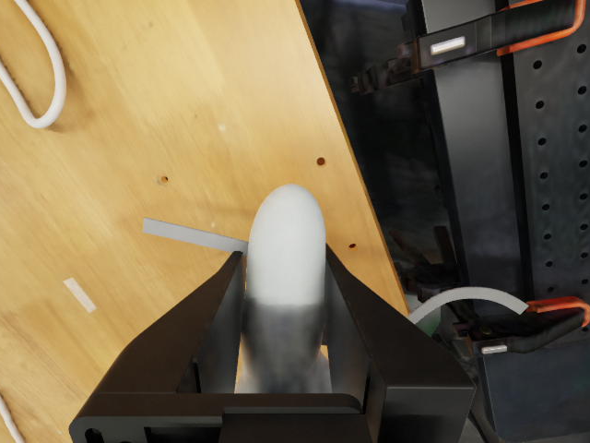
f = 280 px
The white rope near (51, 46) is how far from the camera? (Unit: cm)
19.1 centimetres
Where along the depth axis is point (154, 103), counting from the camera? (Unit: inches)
8.3 inches
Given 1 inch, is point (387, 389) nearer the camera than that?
no
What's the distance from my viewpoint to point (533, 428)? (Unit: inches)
12.6 inches
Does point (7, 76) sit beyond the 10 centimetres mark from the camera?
yes
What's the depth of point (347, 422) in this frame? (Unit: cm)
5.6 centimetres
